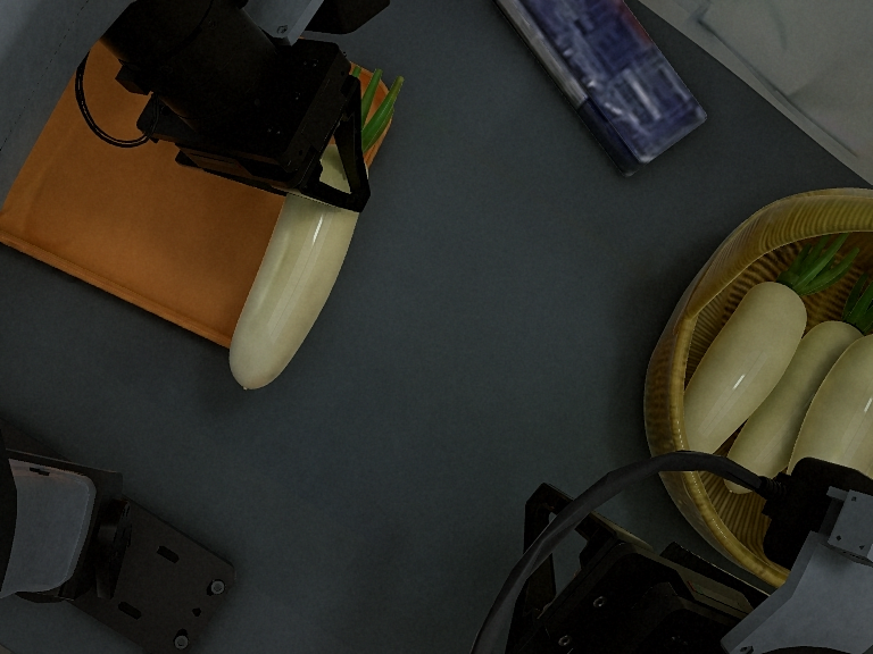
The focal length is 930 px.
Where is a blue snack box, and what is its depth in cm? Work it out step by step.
Location: (604, 52)
Opposite edges: (559, 90), (643, 27)
Size in the image = sqrt((643 - 559)**2 + (90 - 27)**2) = 105 px
Real size ~ 7.3 cm
Distance = focal length * real size / size in the image = 930 * 7.3 / 105 = 64.7 cm
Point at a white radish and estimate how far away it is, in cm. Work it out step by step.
Location: (749, 329)
Opposite edges: (732, 314), (792, 356)
Size in the image = sqrt((792 - 732)**2 + (356 - 314)**2) = 73 px
Real size ~ 4.8 cm
Distance = focal length * real size / size in the image = 930 * 4.8 / 73 = 61.2 cm
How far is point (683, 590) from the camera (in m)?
0.329
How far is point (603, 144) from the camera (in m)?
0.673
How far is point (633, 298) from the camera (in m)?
0.671
